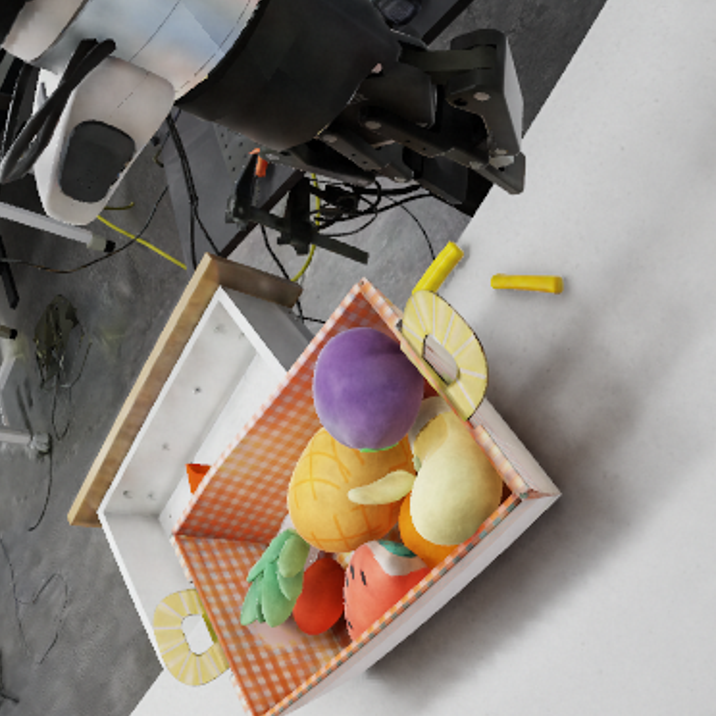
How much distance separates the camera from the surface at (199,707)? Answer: 0.643 m.
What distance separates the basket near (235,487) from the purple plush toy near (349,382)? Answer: 0.170 m.
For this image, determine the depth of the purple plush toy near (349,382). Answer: 0.418 m.
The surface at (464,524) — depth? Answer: 0.360 m.
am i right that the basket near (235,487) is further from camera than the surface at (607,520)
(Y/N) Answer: Y.
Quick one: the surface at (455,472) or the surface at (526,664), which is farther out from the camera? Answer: The surface at (526,664).
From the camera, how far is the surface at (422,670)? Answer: 0.485 m.
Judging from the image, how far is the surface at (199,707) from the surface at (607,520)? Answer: 0.450 m.
